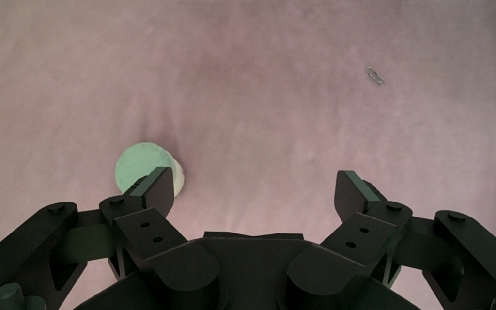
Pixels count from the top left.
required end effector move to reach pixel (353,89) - Right 0.11 m, up 0.03 m and forward 0.18 m.
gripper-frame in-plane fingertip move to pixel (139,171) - Left 0.11 m and down 0.03 m.
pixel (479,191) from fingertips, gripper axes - Right 0.22 m, down 0.06 m and forward 0.12 m.
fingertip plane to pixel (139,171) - 0.10 m.
